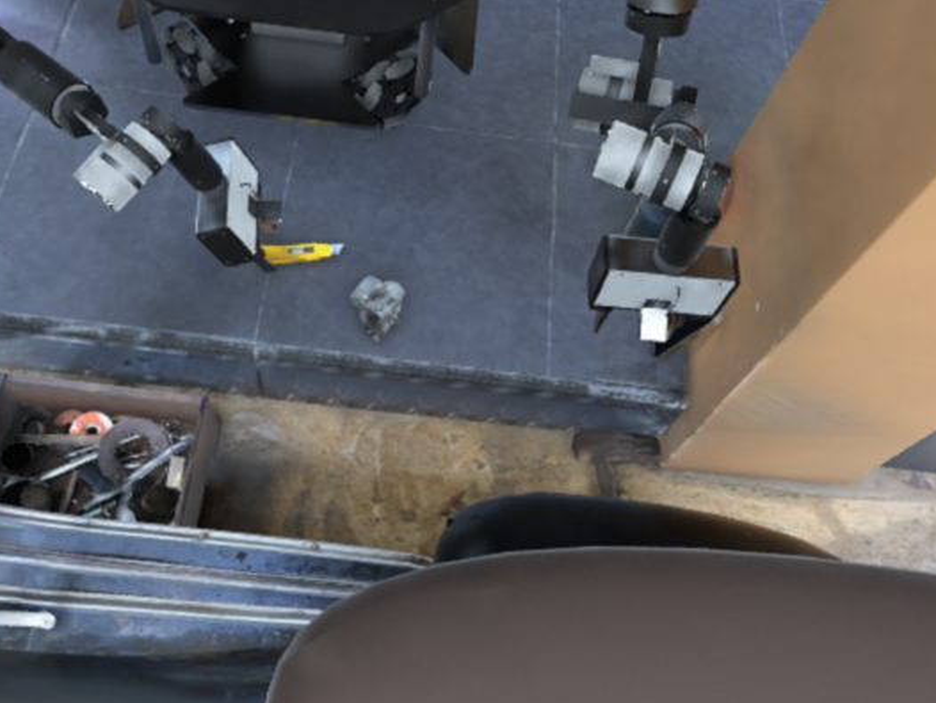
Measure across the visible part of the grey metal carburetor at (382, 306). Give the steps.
Real span ~ 7.9 cm
Opposite edges: (362, 281), (397, 325)
Span in pixels = sqrt((397 - 362)**2 + (325 - 281)**2) = 56 px
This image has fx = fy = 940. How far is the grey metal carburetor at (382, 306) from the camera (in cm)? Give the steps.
Depth = focal length * real span / span in pixels = 940 * 7.9 / 56 = 132.6 cm
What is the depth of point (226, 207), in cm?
116.2
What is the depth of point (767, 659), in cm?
55.5
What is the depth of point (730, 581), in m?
0.586
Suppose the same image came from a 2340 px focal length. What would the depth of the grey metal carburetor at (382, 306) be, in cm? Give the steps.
Depth = focal length * real span / span in pixels = 2340 * 7.9 / 56 = 330.1 cm
